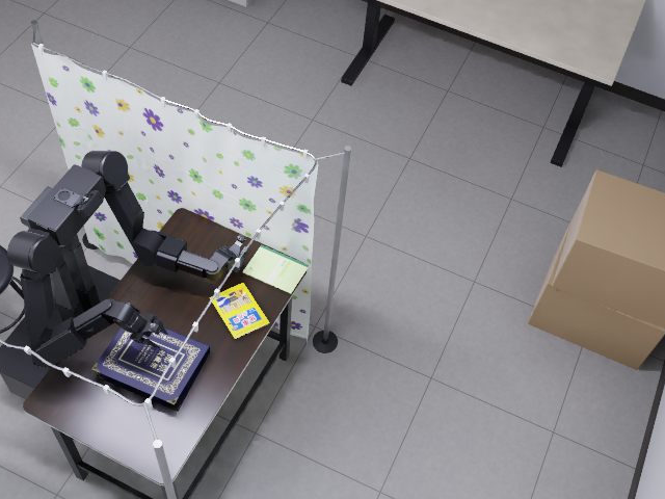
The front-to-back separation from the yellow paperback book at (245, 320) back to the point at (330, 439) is two feet.
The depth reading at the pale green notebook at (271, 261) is eleven feet.
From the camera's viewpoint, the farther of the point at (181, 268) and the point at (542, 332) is the point at (542, 332).
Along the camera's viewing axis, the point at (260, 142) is ten feet out.
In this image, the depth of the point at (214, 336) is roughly ten feet.
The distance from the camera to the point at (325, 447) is twelve feet.
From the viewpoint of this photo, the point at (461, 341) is thirteen feet away.
